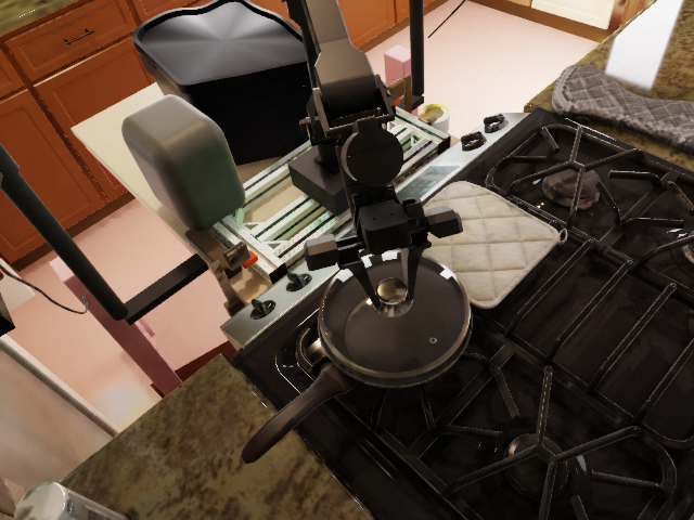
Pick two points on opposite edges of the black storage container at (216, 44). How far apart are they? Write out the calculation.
Real size: about 32.6 cm
Edges: (145, 58), (297, 29)
Size in the image = sqrt((297 - 145)^2 + (58 - 29)^2) = 155 px
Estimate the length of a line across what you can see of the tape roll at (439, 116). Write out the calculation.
Real size: about 7.4 cm
Edges: (421, 108), (449, 122)
Size in the image = sqrt((449 - 421)^2 + (122 - 108)^2) = 31 px
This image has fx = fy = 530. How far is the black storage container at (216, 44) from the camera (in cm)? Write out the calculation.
Distance = focal length * real size / size in the image = 530 * 32.6 / 155 = 111.5 cm
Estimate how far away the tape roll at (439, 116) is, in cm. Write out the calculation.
Distance = focal length * real size / size in the image = 530 * 7.4 / 31 = 126.5 cm
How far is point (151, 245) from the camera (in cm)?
226.1
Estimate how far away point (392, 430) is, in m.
0.709
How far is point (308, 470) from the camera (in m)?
0.683
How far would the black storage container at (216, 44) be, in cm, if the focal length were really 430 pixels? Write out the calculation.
Distance = focal length * real size / size in the image = 430 * 32.6 / 155 = 90.4 cm
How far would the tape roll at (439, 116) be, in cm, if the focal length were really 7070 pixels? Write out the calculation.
Distance = focal length * real size / size in the image = 7070 * 7.4 / 31 = 1687.7 cm
